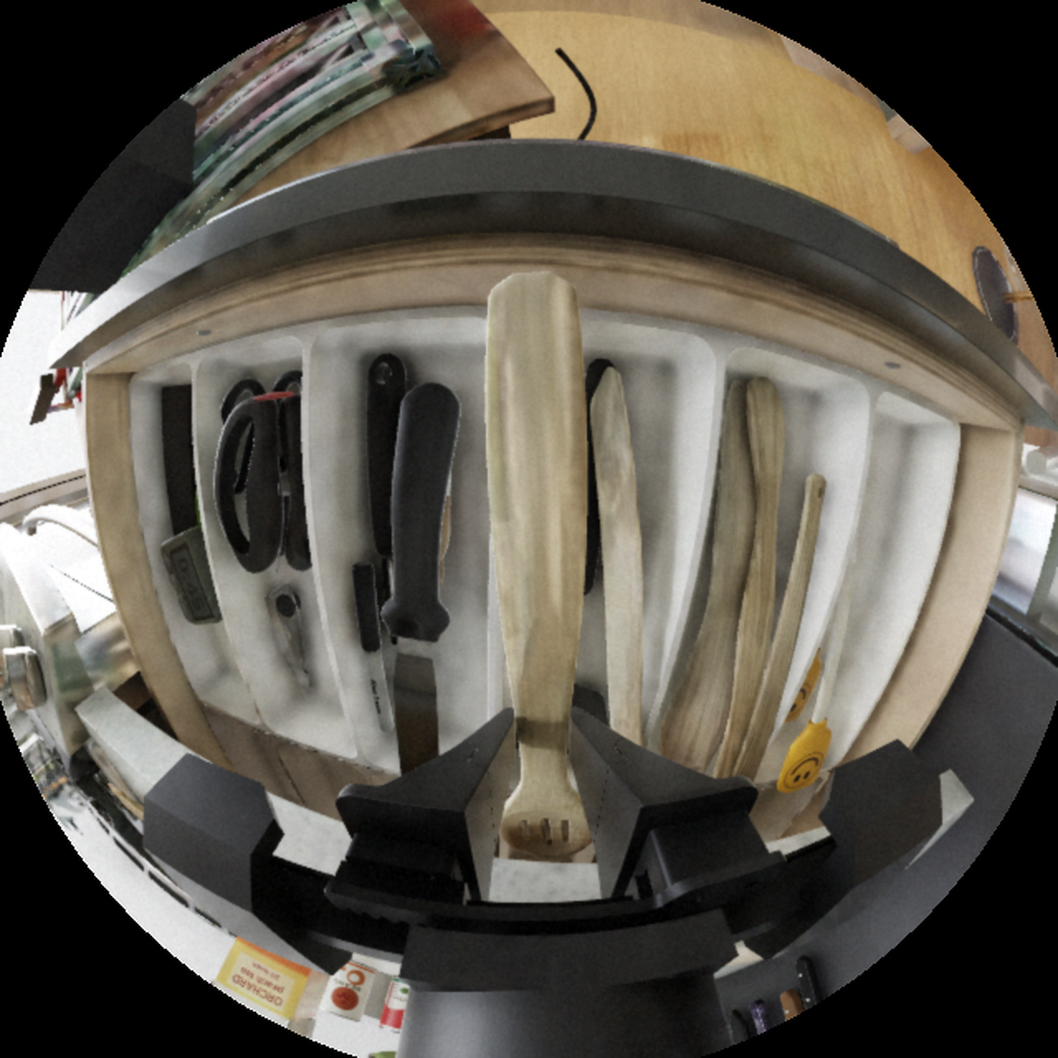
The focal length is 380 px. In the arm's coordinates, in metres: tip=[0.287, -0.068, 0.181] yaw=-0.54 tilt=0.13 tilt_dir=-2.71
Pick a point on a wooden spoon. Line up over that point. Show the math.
Wooden spoon: at (762, 574)
Spot straight below the gripper: (551, 602)
Gap right in the picture ≈ 0.114 m
Gap up in the picture ≈ 0.030 m
Picture right, in the arm's axes = (cos(yaw), sin(yaw)) = (cos(-0.54), sin(-0.54)) = (0.858, -0.514)
Picture up, in the arm's axes = (-sin(yaw), cos(yaw)) = (0.514, 0.858)
Move = gap right · picture right + gap up · picture up = 0.114 · (0.858, -0.514) + 0.030 · (0.514, 0.858) = (0.113, -0.033) m
Target = tip + move = (0.287, -0.068) + (0.113, -0.033) = (0.400, -0.101) m
Length of the move = √(0.113² + (-0.033)²) = 0.118 m
Lined up already (within 0.02 m)? 0.118 ≥ 0.02, so no
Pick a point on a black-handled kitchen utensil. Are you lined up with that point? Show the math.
Black-handled kitchen utensil: at (425, 615)
Spot straight below the gripper: (551, 602)
Gap right in the picture ≈ -0.063 m
Gap up in the picture ≈ 0.009 m, after correcting for the viewing angle (in raw pixels, the point is below the landing spot)
Picture right, in the arm's axes = (cos(yaw), sin(yaw)) = (cos(-0.54), sin(-0.54)) = (0.858, -0.514)
Picture up, in the arm's axes = (-sin(yaw), cos(yaw)) = (0.514, 0.858)
Move = gap right · picture right + gap up · picture up = -0.063 · (0.858, -0.514) + 0.009 · (0.514, 0.858) = (-0.049, 0.040) m
Target = tip + move = (0.287, -0.068) + (-0.049, 0.040) = (0.238, -0.028) m
Length of the move = √((-0.049)² + 0.040²) = 0.063 m
Lined up (within 0.02 m)? 0.063 ≥ 0.02, so no
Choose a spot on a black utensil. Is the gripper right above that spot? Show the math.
Black utensil: at (266, 476)
Spot straight below the gripper: (551, 602)
Gap right in the picture ≈ -0.146 m
Gap up in the picture ≈ 0.083 m
Picture right, in the arm's axes = (cos(yaw), sin(yaw)) = (cos(-0.54), sin(-0.54)) = (0.858, -0.514)
Picture up, in the arm's axes = (-sin(yaw), cos(yaw)) = (0.514, 0.858)
Move = gap right · picture right + gap up · picture up = -0.146 · (0.858, -0.514) + 0.083 · (0.514, 0.858) = (-0.083, 0.146) m
Target = tip + move = (0.287, -0.068) + (-0.083, 0.146) = (0.204, 0.078) m
Length of the move = √((-0.083)² + 0.146²) = 0.168 m
Lined up (within 0.02 m)? 0.168 ≥ 0.02, so no
